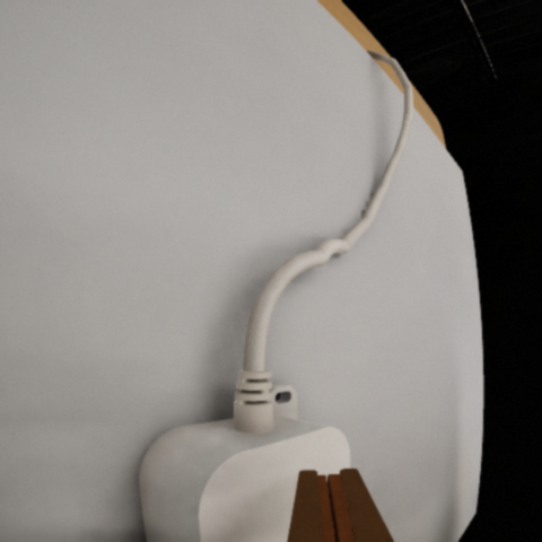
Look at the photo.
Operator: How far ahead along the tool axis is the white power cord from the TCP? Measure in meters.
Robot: 0.046 meters
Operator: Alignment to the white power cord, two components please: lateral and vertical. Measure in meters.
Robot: 0.016 meters to the left; 0.051 meters up
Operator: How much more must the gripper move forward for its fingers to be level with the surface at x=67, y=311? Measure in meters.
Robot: 0.006 meters
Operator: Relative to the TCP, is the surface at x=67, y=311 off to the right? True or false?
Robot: false
